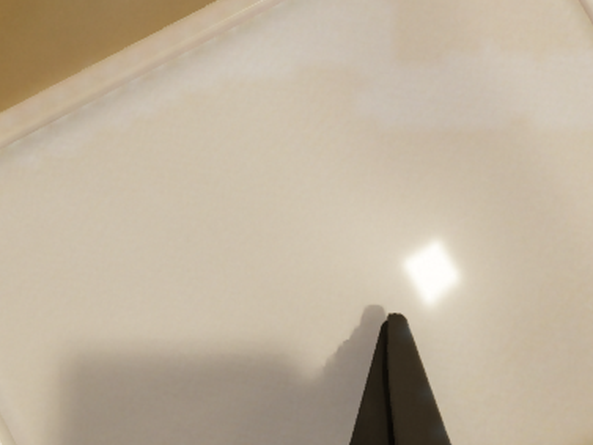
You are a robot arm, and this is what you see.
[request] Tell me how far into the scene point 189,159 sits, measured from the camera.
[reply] 5.1 inches
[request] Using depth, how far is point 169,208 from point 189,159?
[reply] 0.5 inches
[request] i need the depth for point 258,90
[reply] 5.1 inches
